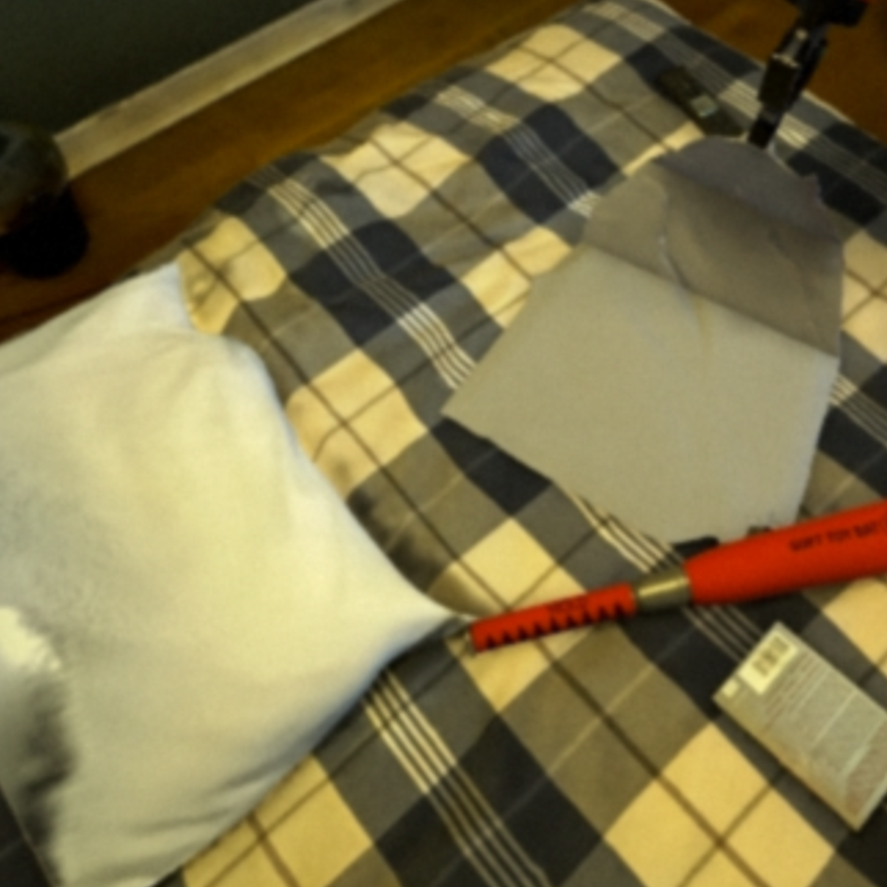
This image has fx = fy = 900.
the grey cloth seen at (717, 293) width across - 394 millimetres
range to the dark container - 1862 millimetres
